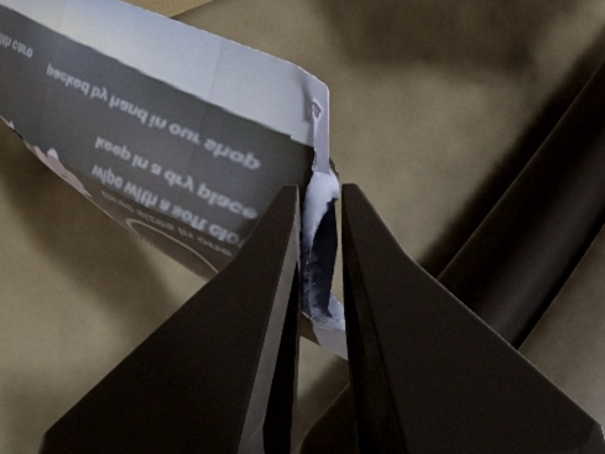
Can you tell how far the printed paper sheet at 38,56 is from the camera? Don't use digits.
one hundred fifty-six millimetres

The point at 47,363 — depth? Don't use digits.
two hundred ninety-six millimetres

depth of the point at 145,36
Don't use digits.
one hundred thirty-eight millimetres

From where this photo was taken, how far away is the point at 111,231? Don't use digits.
three hundred three millimetres

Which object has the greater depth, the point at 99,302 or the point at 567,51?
the point at 567,51

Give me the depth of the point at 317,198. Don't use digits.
one hundred sixteen millimetres

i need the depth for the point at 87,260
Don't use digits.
two hundred ninety-nine millimetres

